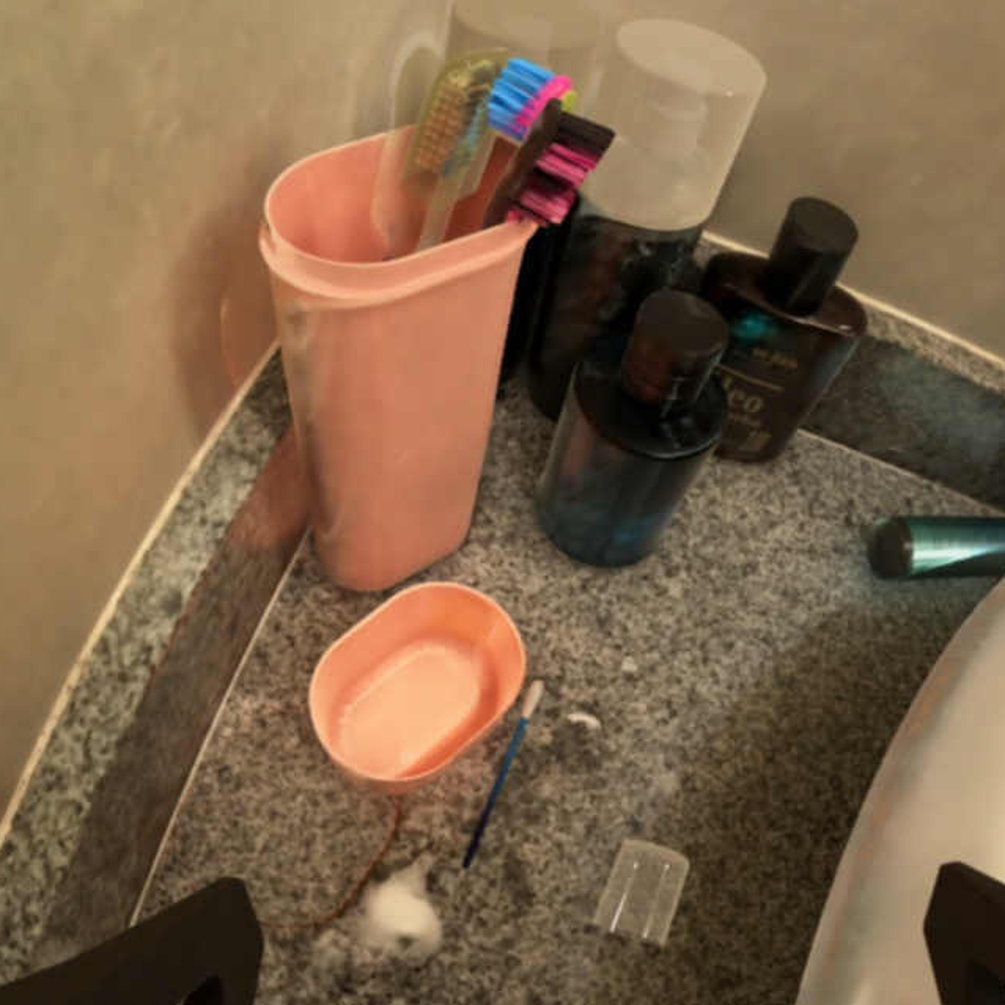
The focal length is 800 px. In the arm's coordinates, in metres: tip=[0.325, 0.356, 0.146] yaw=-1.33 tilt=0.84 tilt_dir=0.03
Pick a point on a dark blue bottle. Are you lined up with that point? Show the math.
Dark blue bottle: at (629, 491)
Spot straight below the gripper: (493, 928)
Offset right in the picture ≈ 0.037 m
Offset up in the picture ≈ 0.132 m
Picture right, in the arm's axes = (cos(yaw), sin(yaw)) = (cos(-1.33), sin(-1.33)) = (0.238, -0.971)
Picture up, in the arm's axes = (-sin(yaw), cos(yaw)) = (0.971, 0.238)
Move = offset right × picture right + offset up × picture up = 0.037 × (0.238, -0.971) + 0.132 × (0.971, 0.238) = (0.137, -0.005) m
Goal = tip + move = (0.325, 0.356) + (0.137, -0.005) = (0.462, 0.351) m
Length of the move = √(0.137² + (-0.005)²) = 0.137 m
Lined up (within 0.02 m)? 0.137 ≥ 0.02, so no
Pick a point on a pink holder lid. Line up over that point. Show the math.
Pink holder lid: at (436, 691)
Spot straight below the gripper: (493, 928)
Offset right in the picture ≈ -0.020 m
Offset up in the picture ≈ 0.079 m
Picture right, in the arm's axes = (cos(yaw), sin(yaw)) = (cos(-1.33), sin(-1.33)) = (0.238, -0.971)
Picture up, in the arm's axes = (-sin(yaw), cos(yaw)) = (0.971, 0.238)
Move = offset right × picture right + offset up × picture up = -0.020 × (0.238, -0.971) + 0.079 × (0.971, 0.238) = (0.072, 0.038) m
Goal = tip + move = (0.325, 0.356) + (0.072, 0.038) = (0.397, 0.394) m
Length of the move = √(0.072² + 0.038²) = 0.081 m
Already lined up (within 0.02 m)? 0.081 ≥ 0.02, so no
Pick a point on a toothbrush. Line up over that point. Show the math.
Toothbrush: at (565, 161)
Spot straight below the gripper: (493, 928)
Offset right in the picture ≈ -0.007 m (as if seen from straight overhead; perspective puts the point's pixel right of the landing spot)
Offset up in the picture ≈ 0.137 m
Picture right, in the arm's axes = (cos(yaw), sin(yaw)) = (cos(-1.33), sin(-1.33)) = (0.238, -0.971)
Picture up, in the arm's axes = (-sin(yaw), cos(yaw)) = (0.971, 0.238)
Move = offset right × picture right + offset up × picture up = -0.007 × (0.238, -0.971) + 0.137 × (0.971, 0.238) = (0.131, 0.039) m
Goal = tip + move = (0.325, 0.356) + (0.131, 0.039) = (0.456, 0.395) m
Length of the move = √(0.131² + 0.039²) = 0.137 m
Already lined up (within 0.02 m)? 0.137 ≥ 0.02, so no
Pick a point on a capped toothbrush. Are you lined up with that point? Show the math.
Capped toothbrush: at (441, 162)
Spot straight below the gripper: (493, 928)
Offset right in the picture ≈ -0.032 m
Offset up in the picture ≈ 0.150 m
Picture right, in the arm's axes = (cos(yaw), sin(yaw)) = (cos(-1.33), sin(-1.33)) = (0.238, -0.971)
Picture up, in the arm's axes = (-sin(yaw), cos(yaw)) = (0.971, 0.238)
Move = offset right × picture right + offset up × picture up = -0.032 × (0.238, -0.971) + 0.150 × (0.971, 0.238) = (0.138, 0.067) m
Goal = tip + move = (0.325, 0.356) + (0.138, 0.067) = (0.463, 0.423) m
Length of the move = √(0.138² + 0.067²) = 0.153 m
Lined up (within 0.02 m)? 0.153 ≥ 0.02, so no
